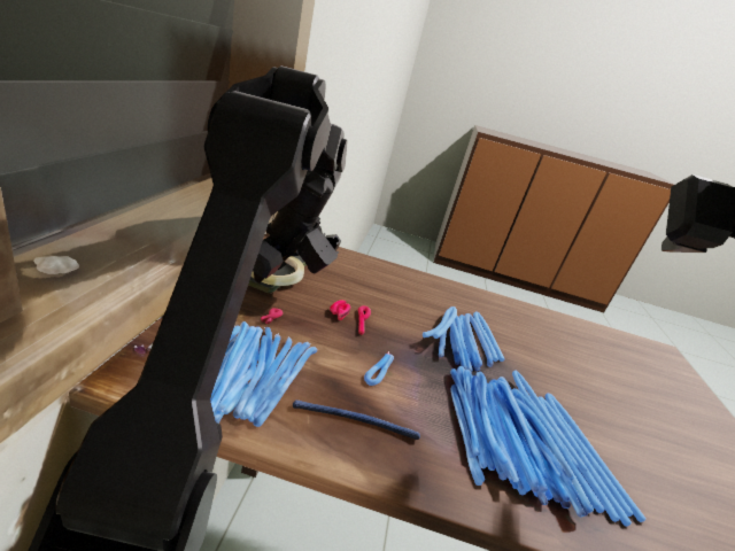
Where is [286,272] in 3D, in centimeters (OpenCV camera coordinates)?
(-14.7, -0.5, 75.0)

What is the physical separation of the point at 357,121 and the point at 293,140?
50.95 inches

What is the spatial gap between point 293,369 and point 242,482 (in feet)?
2.764

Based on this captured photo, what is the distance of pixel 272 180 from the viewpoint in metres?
0.303

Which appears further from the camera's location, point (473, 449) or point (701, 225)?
point (473, 449)

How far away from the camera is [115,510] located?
232 mm

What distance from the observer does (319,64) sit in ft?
3.030

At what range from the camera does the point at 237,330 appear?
581mm

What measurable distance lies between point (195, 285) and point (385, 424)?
1.000 ft

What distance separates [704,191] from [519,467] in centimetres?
34.2

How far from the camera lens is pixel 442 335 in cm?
67.9

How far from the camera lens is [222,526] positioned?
1071 millimetres

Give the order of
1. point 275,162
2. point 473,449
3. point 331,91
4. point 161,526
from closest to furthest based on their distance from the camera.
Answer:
point 161,526, point 275,162, point 473,449, point 331,91

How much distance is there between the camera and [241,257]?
0.947 feet

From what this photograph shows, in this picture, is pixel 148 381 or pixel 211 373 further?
pixel 211 373

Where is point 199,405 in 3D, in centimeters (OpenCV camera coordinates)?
(-10.8, 8.4, 26.5)

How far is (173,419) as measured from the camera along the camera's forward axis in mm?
253
